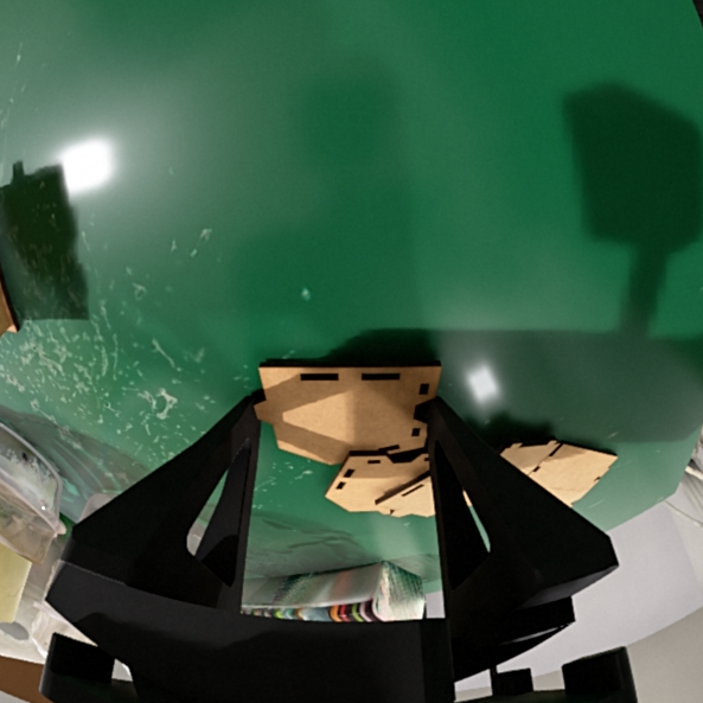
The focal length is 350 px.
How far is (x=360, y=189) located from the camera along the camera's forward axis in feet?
0.247

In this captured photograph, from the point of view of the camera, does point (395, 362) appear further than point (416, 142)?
Yes

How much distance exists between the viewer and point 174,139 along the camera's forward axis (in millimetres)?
65

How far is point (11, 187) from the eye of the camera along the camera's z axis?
0.210ft

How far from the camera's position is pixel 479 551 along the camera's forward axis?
90 millimetres

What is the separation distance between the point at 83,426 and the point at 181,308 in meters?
0.103

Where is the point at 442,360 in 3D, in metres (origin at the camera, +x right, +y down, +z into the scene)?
(0.029, 0.003, 0.107)

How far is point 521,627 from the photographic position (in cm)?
5.1

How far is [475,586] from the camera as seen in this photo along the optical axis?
66mm

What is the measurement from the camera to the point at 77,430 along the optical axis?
13.7cm

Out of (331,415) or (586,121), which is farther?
(331,415)

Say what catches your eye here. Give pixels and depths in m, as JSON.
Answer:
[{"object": "slotted tan panel", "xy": [313, 410], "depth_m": 0.115}]

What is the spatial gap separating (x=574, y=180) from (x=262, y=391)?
115 millimetres

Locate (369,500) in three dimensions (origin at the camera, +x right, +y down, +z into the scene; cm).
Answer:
(0.8, 7.0, 15.4)

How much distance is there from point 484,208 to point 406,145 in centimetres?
2.5

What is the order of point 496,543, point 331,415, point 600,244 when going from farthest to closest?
1. point 331,415
2. point 600,244
3. point 496,543

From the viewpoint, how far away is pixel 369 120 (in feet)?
0.213

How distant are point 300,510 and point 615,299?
0.173m
